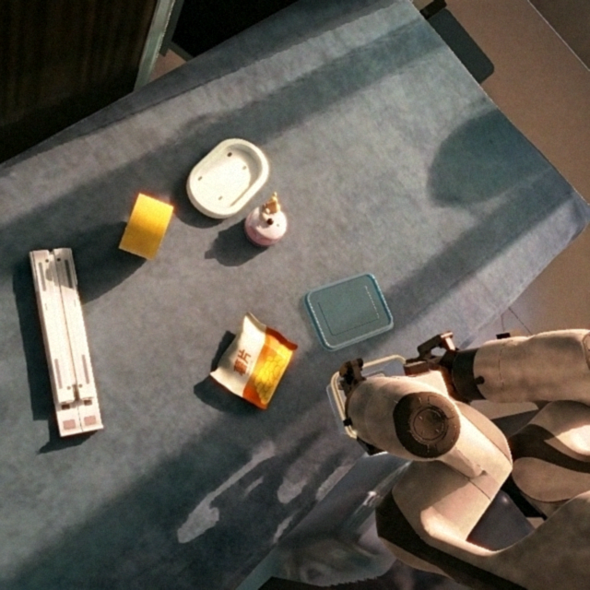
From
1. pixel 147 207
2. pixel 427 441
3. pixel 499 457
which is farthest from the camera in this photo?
pixel 147 207

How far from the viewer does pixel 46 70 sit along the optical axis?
119.4 centimetres

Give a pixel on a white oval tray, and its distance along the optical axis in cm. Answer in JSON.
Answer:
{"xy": [224, 168], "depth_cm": 119.0}

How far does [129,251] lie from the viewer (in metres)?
1.054

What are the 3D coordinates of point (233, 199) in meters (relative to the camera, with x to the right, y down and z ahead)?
(-0.104, -0.162, 1.179)

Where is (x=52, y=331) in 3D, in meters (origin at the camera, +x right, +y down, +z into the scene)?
(-0.348, 0.052, 0.995)

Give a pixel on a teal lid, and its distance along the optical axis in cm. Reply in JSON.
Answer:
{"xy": [347, 314], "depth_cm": 119.5}

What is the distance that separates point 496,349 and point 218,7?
1314mm

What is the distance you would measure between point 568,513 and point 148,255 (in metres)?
0.687

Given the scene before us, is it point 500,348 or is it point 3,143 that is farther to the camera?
point 3,143

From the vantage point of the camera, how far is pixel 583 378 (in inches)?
32.40

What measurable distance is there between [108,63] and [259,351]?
619mm

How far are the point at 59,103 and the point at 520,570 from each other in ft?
3.706

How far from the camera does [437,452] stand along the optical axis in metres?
0.722

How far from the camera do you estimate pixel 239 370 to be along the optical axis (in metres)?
1.076

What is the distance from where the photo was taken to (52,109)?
1321 mm

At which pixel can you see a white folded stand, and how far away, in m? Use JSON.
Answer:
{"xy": [73, 382], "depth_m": 0.988}

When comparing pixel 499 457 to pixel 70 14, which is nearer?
pixel 499 457

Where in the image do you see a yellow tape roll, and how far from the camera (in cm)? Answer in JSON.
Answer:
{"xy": [147, 213], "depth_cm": 102.7}

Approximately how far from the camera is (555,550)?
1.946 feet

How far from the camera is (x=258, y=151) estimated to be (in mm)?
1210
